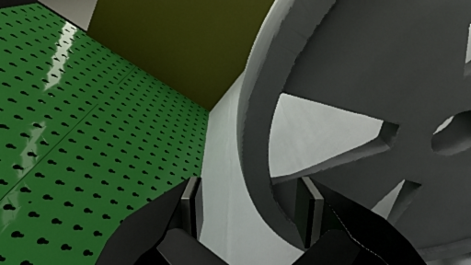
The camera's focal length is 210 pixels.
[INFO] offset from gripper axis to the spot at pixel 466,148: Right 15 centimetres, then up 1 centimetre.
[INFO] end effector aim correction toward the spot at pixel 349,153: Right 7 centimetres, then up 0 centimetres.
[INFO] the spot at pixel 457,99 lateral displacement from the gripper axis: Right 12 centimetres.
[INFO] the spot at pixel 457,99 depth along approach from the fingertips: 3 centimetres.
